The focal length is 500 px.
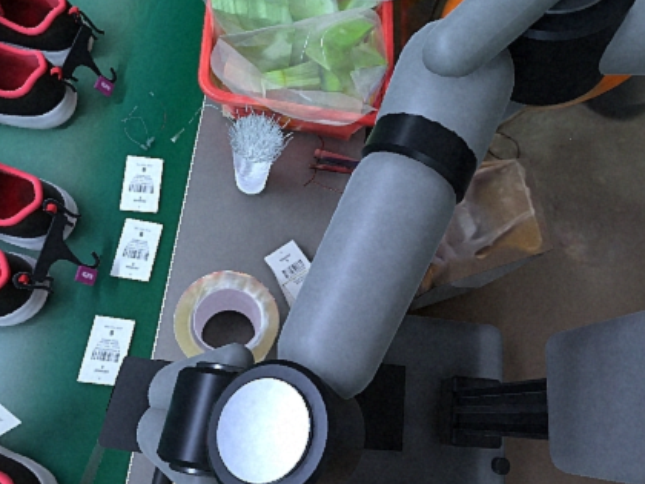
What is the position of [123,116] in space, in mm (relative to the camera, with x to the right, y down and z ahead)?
(-277, -176, 743)

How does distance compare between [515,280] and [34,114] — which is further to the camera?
[515,280]

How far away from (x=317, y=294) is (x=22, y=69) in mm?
668

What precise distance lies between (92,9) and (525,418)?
0.96m

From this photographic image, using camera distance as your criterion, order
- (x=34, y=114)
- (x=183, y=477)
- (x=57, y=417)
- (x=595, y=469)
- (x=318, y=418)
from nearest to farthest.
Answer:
(x=318, y=418) < (x=183, y=477) < (x=595, y=469) < (x=57, y=417) < (x=34, y=114)

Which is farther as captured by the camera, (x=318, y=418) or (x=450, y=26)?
(x=450, y=26)

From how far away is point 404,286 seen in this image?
246 mm

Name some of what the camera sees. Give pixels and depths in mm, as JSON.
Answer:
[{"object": "white barcode tag", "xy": [134, 265], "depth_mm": 674}]

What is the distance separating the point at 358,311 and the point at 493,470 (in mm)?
1128

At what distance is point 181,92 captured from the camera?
77.1cm

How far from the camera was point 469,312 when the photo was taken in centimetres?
149.8

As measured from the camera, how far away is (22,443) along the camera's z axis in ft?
1.94

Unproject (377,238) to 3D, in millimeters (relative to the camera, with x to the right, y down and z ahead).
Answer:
(27, -1, 243)

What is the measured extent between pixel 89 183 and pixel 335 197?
33.0cm

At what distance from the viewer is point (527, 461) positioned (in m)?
1.38

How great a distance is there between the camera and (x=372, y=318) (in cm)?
23.7

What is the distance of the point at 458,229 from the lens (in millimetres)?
1118

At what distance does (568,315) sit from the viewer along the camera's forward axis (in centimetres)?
155.4
